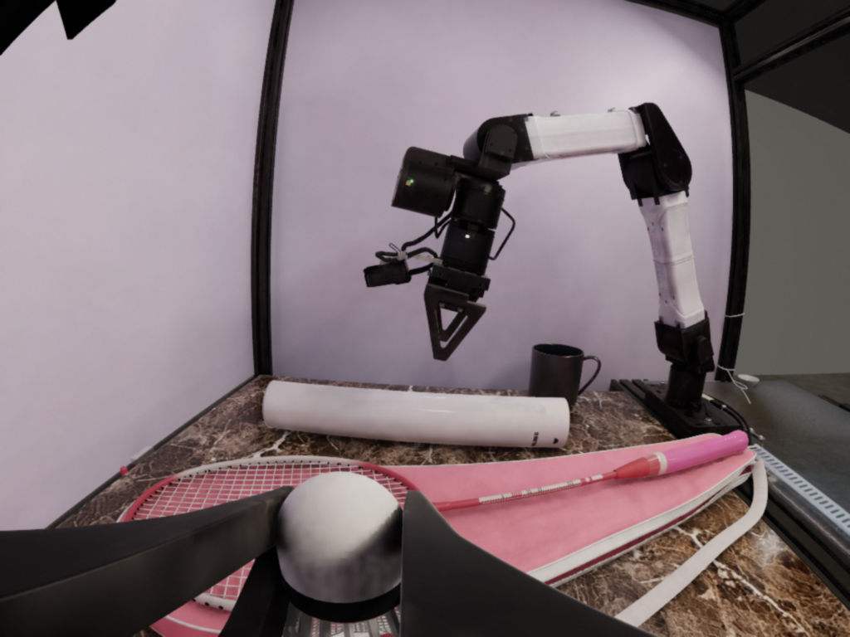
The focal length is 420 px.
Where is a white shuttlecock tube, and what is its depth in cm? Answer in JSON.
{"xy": [358, 420], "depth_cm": 50.5}
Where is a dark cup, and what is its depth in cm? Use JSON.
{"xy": [557, 378], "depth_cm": 65.2}
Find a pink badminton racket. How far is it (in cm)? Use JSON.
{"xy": [225, 466], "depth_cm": 36.2}
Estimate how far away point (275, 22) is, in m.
0.69
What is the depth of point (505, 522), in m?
0.32
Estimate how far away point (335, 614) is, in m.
0.06
